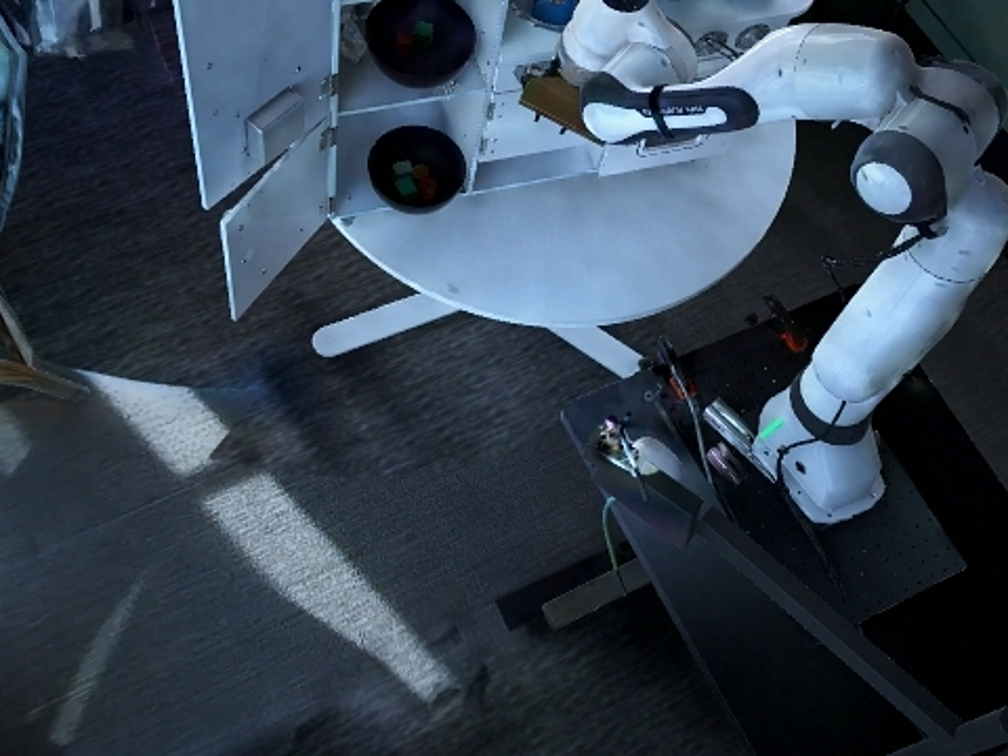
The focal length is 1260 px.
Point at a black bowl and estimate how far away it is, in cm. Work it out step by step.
Position in the image: (437, 156)
Endpoints: (368, 171), (465, 171)
Size in the image = 465 − 368 = 97 px
Actual size ≈ 16.9 cm
Depth = focal length × actual size ÷ size in the image = 1260 × 16.9 ÷ 97 = 219.5 cm
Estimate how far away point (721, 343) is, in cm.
206.5
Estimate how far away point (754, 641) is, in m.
1.844
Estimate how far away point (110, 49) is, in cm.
323.0
